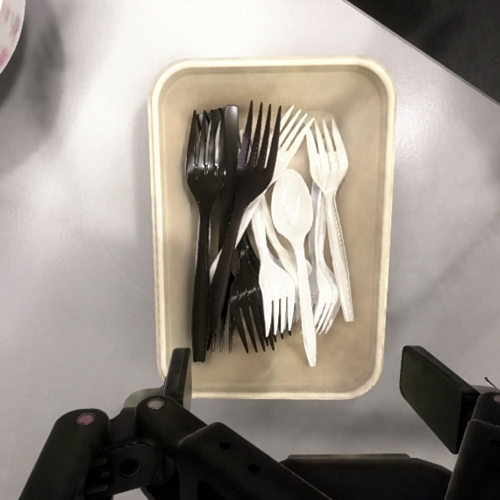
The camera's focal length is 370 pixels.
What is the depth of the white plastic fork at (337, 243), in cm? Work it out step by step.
Actual size ~ 14.5 cm
Endpoints: (323, 119), (347, 321)
Apparent size = sqrt((347 - 323)**2 + (321 - 119)**2) = 203 px
Distance = focal length * actual size / apparent size = 370 * 14.5 / 203 = 26.4 cm
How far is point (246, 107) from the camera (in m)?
0.26
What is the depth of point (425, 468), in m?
0.09
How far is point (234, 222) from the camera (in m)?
0.26
